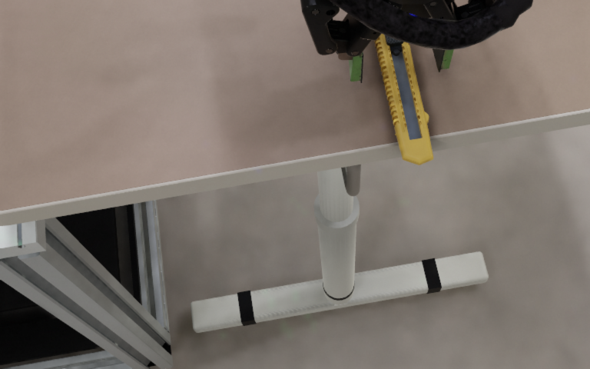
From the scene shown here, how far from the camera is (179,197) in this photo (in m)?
1.526

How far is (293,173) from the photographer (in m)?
0.588

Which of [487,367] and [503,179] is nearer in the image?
[487,367]

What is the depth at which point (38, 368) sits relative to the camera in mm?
1278

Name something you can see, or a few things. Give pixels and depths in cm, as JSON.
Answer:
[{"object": "yellow utility knife", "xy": [406, 120], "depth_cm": 57.4}]

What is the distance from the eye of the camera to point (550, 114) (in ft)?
1.882

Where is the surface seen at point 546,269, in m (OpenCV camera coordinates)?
(0.465, 0.157, 1.425)

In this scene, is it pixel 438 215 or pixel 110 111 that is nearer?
pixel 110 111

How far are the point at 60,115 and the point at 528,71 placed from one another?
14.24 inches

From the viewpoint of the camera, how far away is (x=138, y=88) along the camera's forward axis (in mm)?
604

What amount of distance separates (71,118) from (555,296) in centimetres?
106.6

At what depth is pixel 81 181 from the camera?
57.5 cm

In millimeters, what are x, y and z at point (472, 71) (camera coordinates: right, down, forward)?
(136, -87, 592)

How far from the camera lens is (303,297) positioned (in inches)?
54.68

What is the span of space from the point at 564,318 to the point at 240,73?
1.000 m

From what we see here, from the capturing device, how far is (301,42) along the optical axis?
0.611 metres

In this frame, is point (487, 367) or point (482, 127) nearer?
point (482, 127)

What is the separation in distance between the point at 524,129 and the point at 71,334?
937 mm
